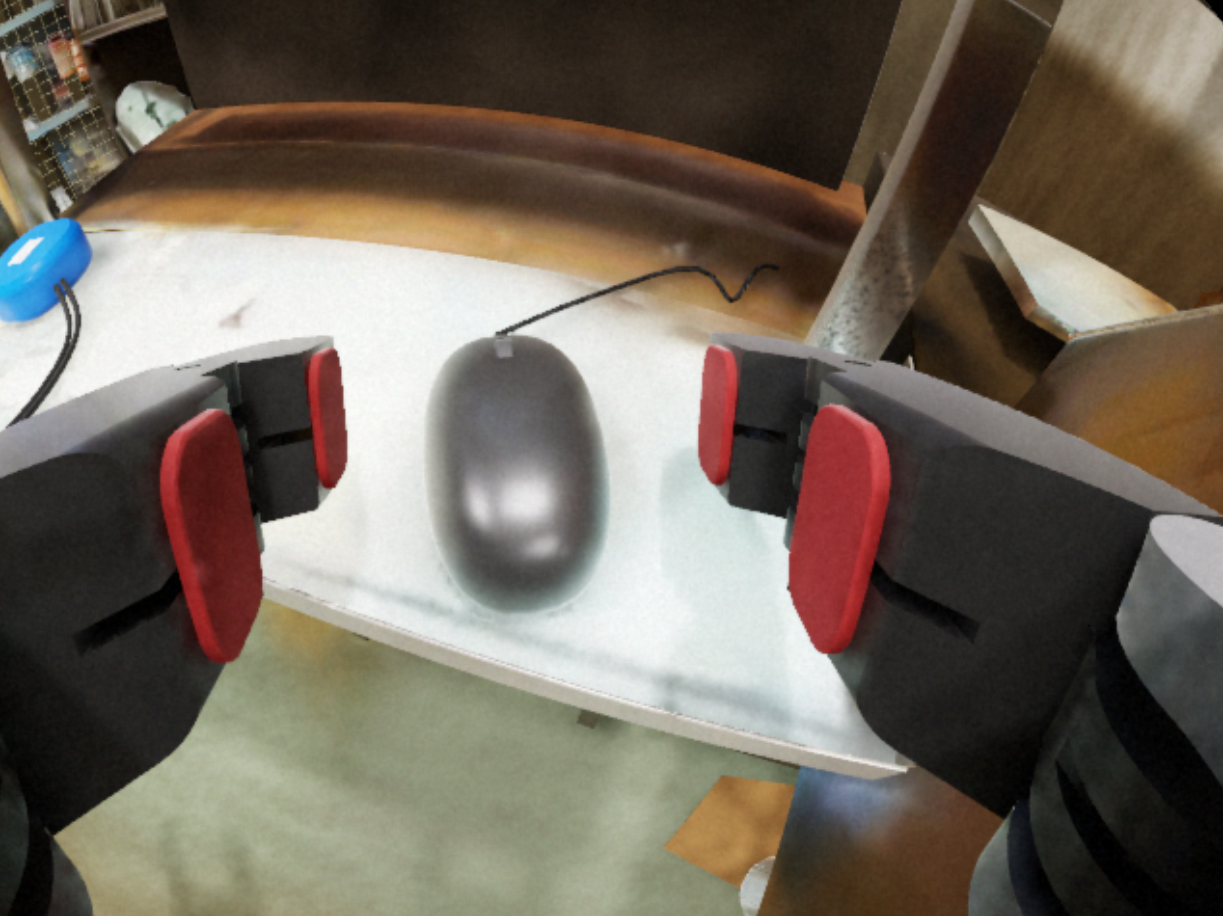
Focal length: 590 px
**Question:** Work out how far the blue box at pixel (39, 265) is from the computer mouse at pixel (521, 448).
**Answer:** The distance separating the blue box at pixel (39, 265) and the computer mouse at pixel (521, 448) is roughly 12.6 inches.

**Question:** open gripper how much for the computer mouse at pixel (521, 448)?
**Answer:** A gripper closing on the computer mouse at pixel (521, 448) needs an opening of about 2.2 inches.

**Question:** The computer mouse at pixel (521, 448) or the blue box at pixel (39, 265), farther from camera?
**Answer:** Checking the computer mouse at pixel (521, 448) against the blue box at pixel (39, 265), the farther from the camera turns out to be the blue box.

